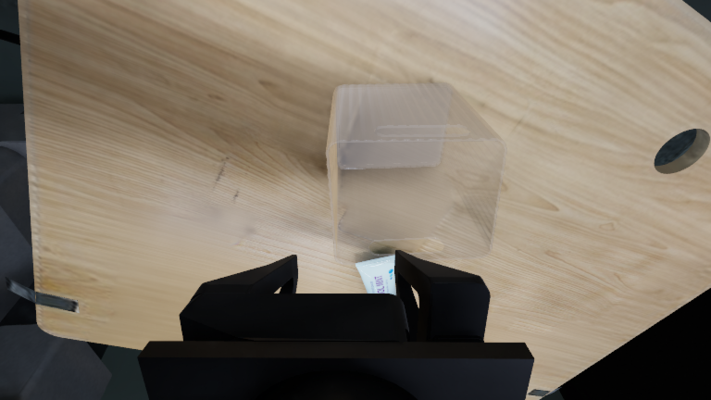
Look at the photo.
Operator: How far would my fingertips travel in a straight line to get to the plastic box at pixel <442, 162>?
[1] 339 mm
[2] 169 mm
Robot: 2
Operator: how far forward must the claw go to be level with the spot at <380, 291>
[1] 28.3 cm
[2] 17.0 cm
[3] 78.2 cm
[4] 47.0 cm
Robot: 2
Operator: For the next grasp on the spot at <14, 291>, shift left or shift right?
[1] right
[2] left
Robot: 2
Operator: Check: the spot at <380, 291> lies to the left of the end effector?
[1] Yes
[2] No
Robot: 2
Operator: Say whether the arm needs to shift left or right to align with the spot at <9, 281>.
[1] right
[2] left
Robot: 2
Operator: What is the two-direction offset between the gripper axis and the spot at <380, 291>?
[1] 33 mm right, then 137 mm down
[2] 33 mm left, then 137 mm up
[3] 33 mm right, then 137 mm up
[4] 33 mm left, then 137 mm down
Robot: 1
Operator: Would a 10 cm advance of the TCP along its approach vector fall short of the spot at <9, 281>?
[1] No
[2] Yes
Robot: 2
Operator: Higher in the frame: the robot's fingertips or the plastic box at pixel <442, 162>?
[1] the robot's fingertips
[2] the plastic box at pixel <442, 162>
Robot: 2
